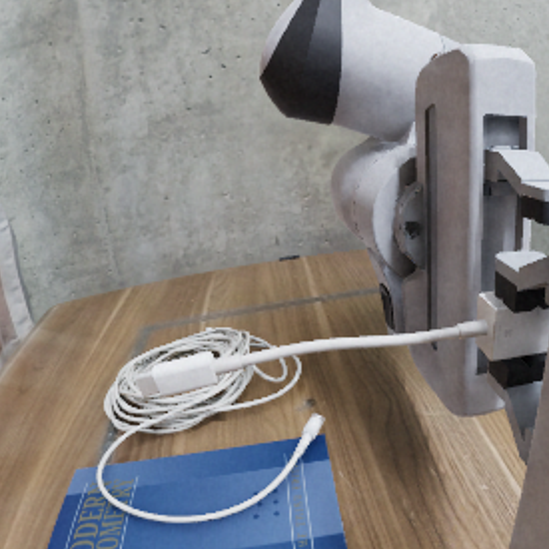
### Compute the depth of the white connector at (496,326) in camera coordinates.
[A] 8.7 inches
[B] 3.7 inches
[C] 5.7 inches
C

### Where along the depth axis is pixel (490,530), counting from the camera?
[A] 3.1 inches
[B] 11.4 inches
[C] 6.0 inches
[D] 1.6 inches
B

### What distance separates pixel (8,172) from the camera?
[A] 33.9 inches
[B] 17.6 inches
A

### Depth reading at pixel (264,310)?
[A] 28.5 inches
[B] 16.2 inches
A

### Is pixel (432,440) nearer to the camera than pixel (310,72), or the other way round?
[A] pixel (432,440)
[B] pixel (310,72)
B

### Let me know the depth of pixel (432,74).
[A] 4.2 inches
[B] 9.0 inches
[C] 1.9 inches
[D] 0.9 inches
B

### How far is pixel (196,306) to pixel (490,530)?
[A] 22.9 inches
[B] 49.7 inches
A

